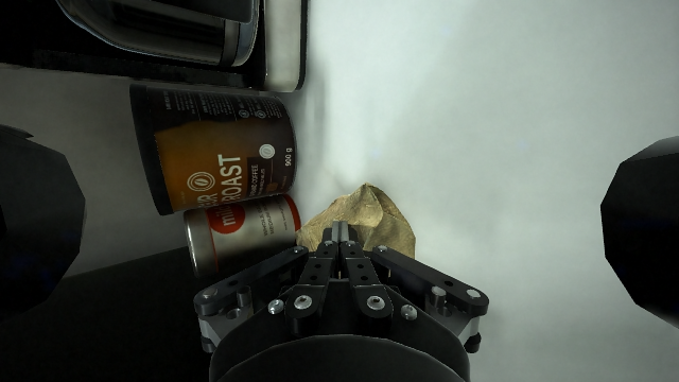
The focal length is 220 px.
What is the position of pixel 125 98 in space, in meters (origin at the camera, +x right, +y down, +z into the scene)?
(-0.320, -0.139, 0.330)

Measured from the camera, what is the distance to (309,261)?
0.108 meters

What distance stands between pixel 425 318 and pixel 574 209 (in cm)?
8.3

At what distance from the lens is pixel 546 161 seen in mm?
102

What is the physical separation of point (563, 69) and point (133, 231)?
1.729 feet

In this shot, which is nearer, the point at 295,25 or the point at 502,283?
the point at 502,283

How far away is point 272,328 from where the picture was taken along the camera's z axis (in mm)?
79

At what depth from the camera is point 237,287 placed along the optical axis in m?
0.099

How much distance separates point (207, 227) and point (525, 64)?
1.045 ft

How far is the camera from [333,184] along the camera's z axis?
249 mm

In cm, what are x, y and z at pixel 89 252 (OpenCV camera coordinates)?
(-38.4, 9.4, 33.9)

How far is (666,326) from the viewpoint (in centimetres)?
8.3

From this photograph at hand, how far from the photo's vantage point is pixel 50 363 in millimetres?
198

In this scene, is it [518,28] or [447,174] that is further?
[447,174]

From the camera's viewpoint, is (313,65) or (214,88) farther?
(214,88)

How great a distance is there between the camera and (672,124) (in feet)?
0.246

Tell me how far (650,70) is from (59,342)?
0.453m

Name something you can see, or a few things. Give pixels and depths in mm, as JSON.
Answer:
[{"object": "brown coffee can", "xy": [224, 136], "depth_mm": 255}]
